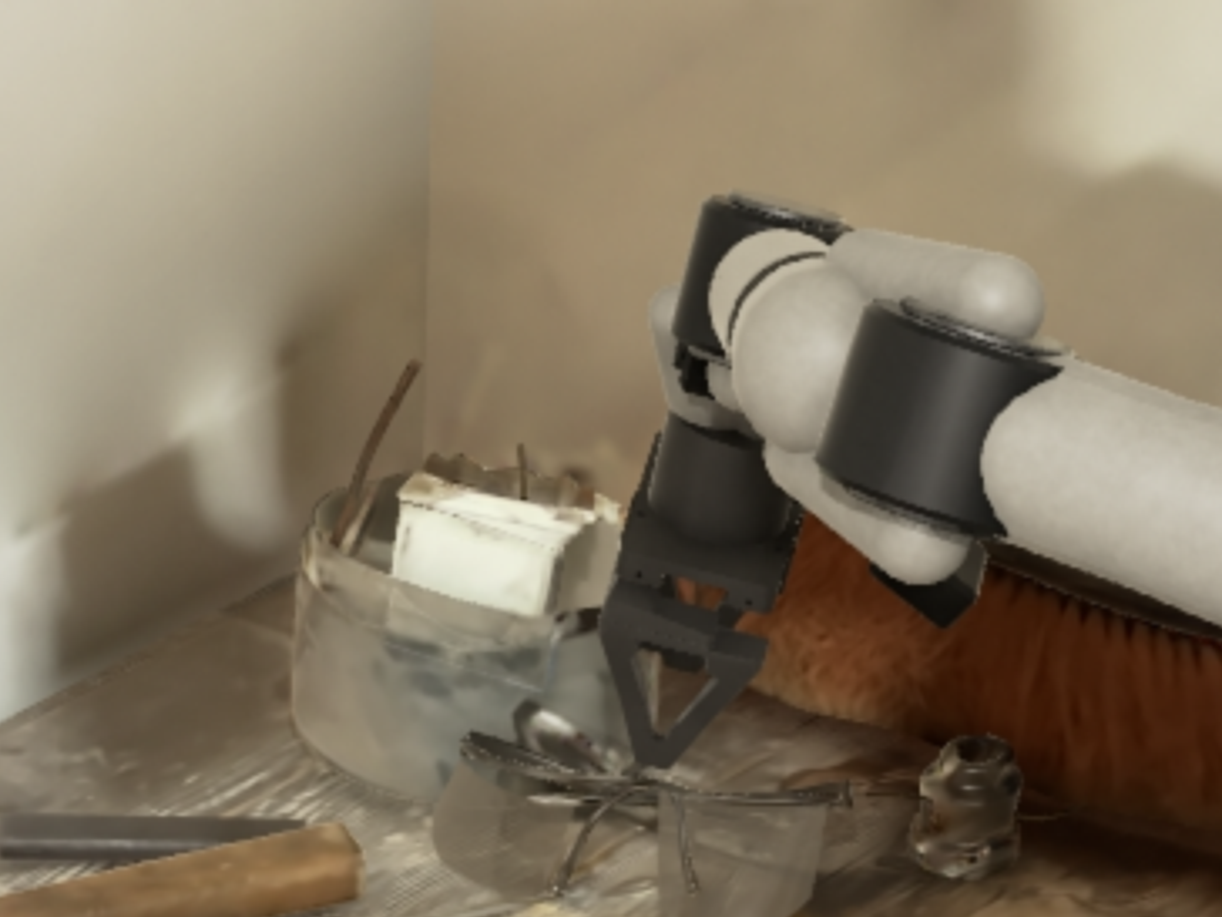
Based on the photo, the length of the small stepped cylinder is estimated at 0.2 feet.
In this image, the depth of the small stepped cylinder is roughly 10.6 feet.
